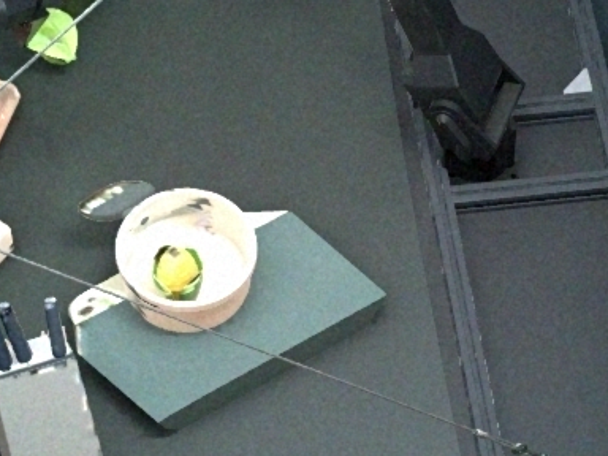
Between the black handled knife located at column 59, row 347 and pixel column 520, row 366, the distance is 0.4 meters.
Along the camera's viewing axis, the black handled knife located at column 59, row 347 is 2.2 meters out.
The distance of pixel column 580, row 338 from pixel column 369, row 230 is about 0.2 meters.
